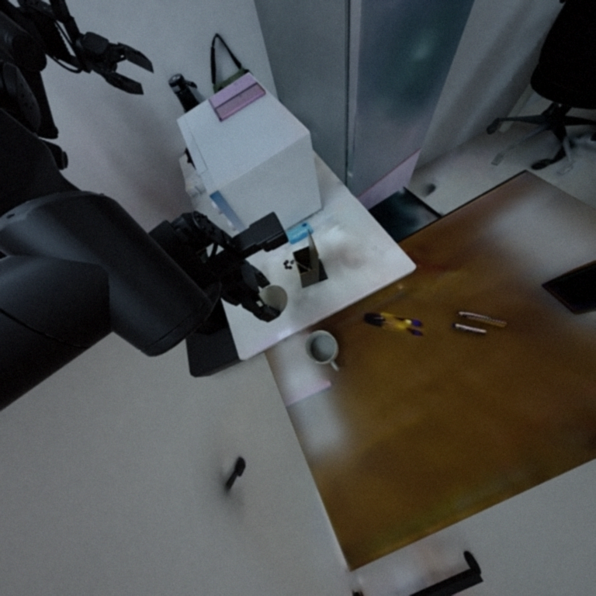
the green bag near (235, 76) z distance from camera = 87.1cm
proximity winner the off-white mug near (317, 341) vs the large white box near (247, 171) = The large white box
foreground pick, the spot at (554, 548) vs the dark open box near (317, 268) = The dark open box near (317, 268)
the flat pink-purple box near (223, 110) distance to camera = 56.6cm
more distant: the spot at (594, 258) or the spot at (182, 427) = The spot at (182, 427)
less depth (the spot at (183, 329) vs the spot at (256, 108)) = The spot at (183, 329)
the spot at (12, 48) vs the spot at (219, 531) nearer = The spot at (12, 48)
